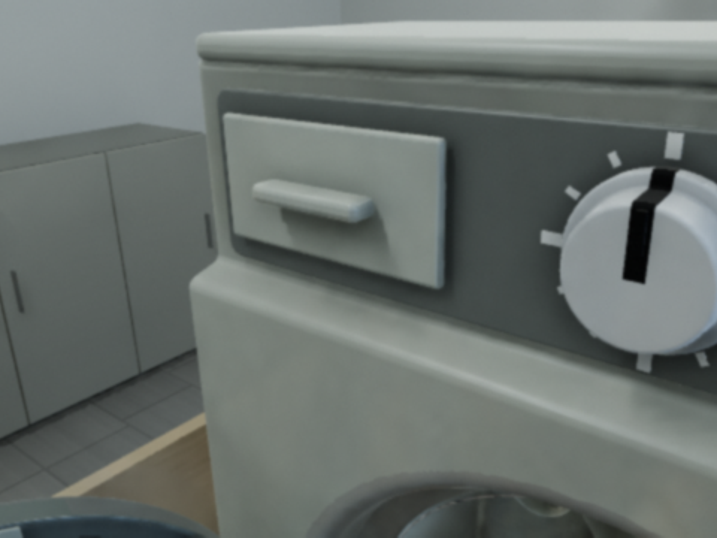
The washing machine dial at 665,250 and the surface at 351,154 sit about 4.2 inches from each other.
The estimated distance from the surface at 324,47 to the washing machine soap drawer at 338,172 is 1.6 inches.
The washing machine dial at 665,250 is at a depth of 6.3 inches.
